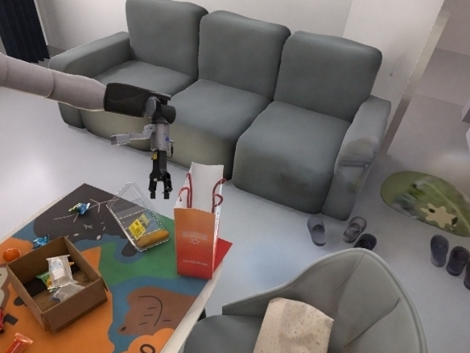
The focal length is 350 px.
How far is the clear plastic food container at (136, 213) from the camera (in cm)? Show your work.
Real span ~ 11.8 cm
Opposite edges: (121, 228), (154, 206)
Apparent span = sqrt((154 - 121)**2 + (228 - 206)**2) = 40 px
Depth = focal length * real span / apparent span = 350 * 11.8 / 40 = 103.2 cm
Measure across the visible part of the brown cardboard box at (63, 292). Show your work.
Real span ~ 21.5 cm
Opposite edges: (36, 249), (80, 318)
Apparent span = sqrt((80 - 36)**2 + (318 - 249)**2) = 82 px
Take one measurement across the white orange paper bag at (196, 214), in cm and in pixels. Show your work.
Real span ~ 31.8 cm
Opposite edges: (188, 276), (204, 164)
Apparent span = sqrt((204 - 188)**2 + (276 - 164)**2) = 113 px
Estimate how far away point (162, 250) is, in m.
1.06
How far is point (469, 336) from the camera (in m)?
1.78
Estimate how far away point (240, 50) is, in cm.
252.3
